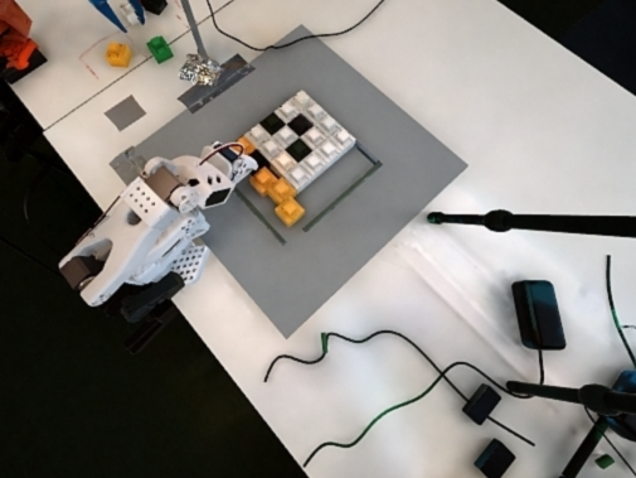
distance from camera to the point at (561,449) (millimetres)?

roughly 432 millimetres

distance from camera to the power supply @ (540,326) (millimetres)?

roughly 434 millimetres

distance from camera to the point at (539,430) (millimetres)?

roughly 434 millimetres

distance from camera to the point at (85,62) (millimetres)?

roughly 494 millimetres

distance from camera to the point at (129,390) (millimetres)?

roughly 1031 millimetres

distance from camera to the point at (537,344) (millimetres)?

roughly 430 millimetres

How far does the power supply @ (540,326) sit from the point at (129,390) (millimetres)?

roughly 1238 millimetres

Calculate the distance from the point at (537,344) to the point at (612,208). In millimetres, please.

roughly 267 millimetres

